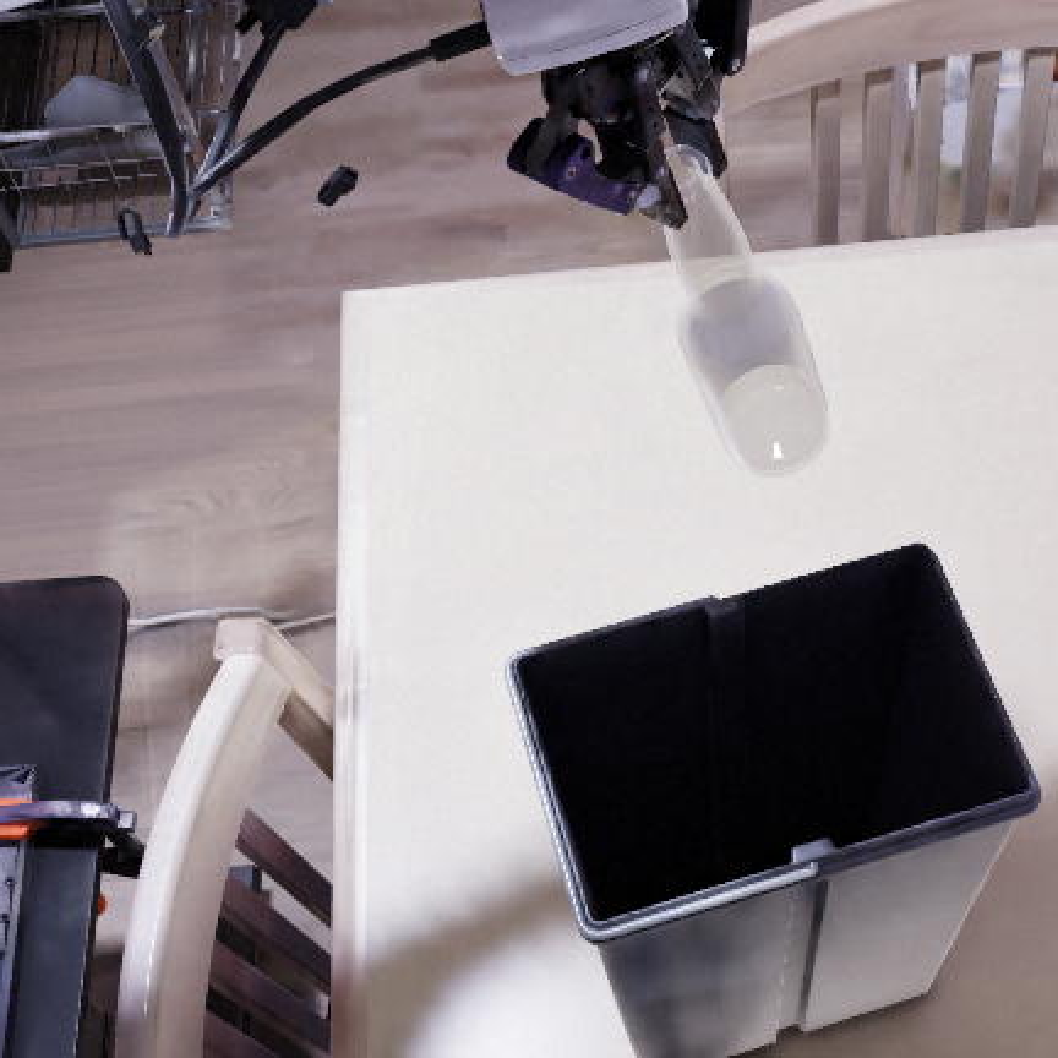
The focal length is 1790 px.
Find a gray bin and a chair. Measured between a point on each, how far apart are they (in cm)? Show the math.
Gray bin: pixel (836, 726), depth ≈ 102.5 cm
Chair: pixel (167, 966), depth ≈ 106.4 cm
Offset across the image ≈ 42.0 cm
Depth offset = 106.4 - 102.5 = 3.9 cm
Straight-line distance = sqrt(offset across the image^2 + depth offset^2) = sqrt(42.0^2 + 3.9^2) = 42.2 cm
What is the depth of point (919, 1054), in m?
1.10
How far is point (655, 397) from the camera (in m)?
1.37
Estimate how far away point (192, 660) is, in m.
2.16
